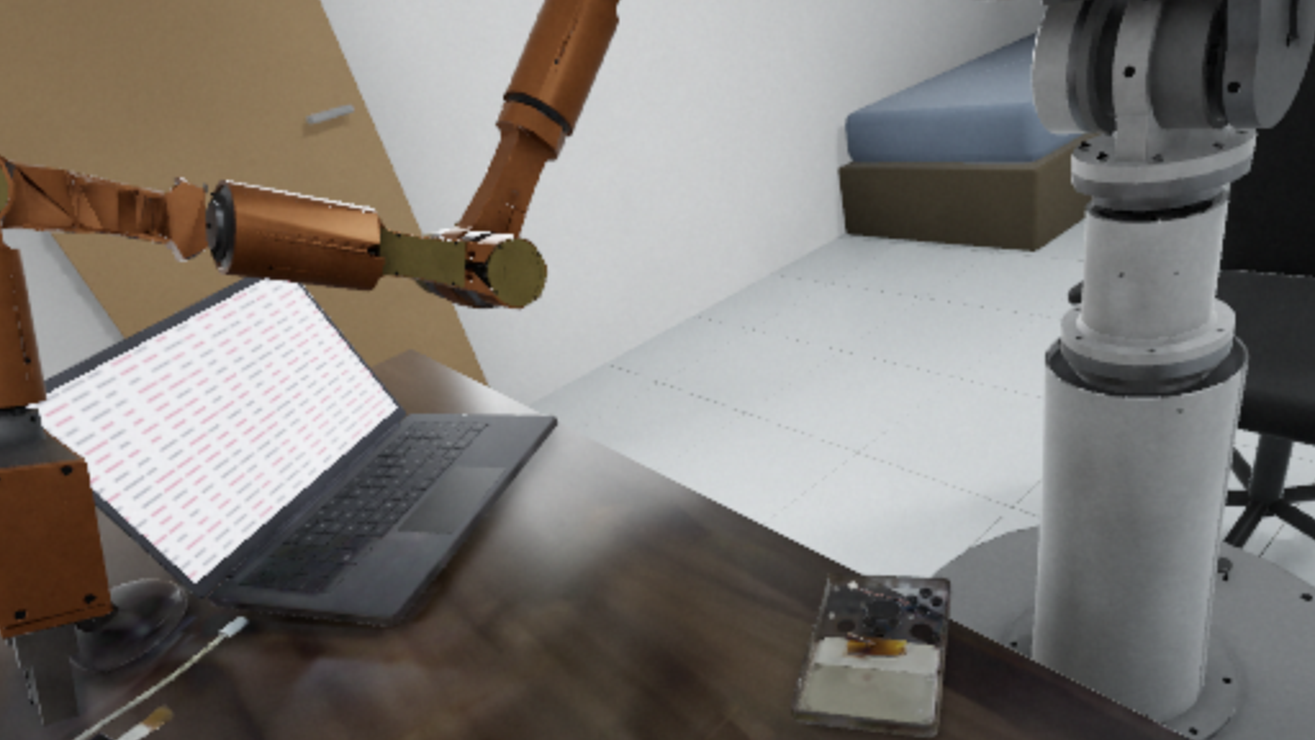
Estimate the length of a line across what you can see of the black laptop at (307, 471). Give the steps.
Actual span ≈ 35.2 cm
Edge pixels: (90, 357), (456, 549)
Span in the image = √((456 - 90)² + (549 - 357)²) = 413 px
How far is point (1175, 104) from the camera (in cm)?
52.9
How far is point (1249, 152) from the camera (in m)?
0.552
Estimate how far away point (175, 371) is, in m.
0.705
